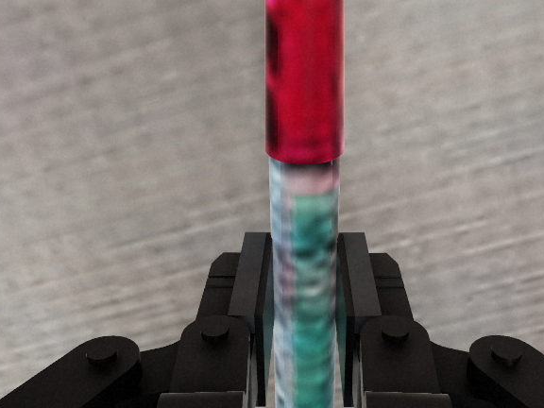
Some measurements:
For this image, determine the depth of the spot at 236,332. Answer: 11.6 cm
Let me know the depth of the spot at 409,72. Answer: 20.4 cm
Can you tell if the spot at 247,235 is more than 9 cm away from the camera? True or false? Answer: True
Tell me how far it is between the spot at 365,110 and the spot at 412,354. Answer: 11.6 cm
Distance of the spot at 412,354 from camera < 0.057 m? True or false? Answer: False
